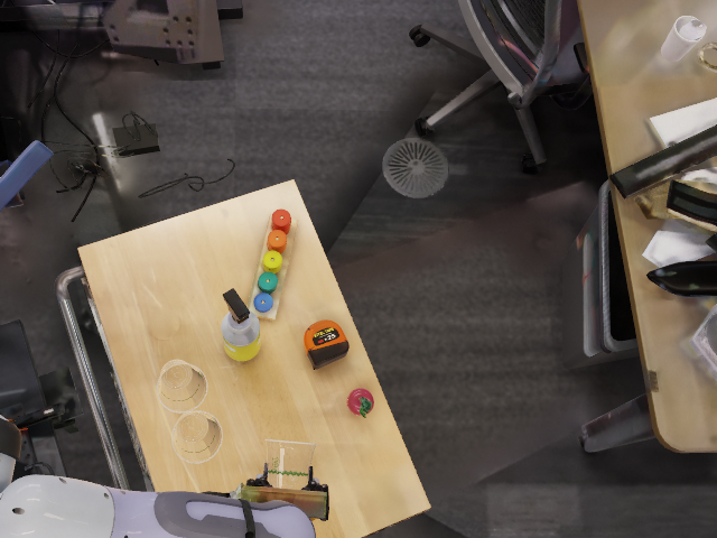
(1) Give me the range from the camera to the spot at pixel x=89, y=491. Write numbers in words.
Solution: Three feet
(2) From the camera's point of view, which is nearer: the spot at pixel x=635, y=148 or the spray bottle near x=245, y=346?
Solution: The spray bottle near x=245, y=346
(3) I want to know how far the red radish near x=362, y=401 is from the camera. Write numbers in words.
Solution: Five feet
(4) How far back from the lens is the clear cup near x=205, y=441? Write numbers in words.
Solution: Five feet
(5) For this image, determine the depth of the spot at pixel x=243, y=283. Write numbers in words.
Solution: Five feet
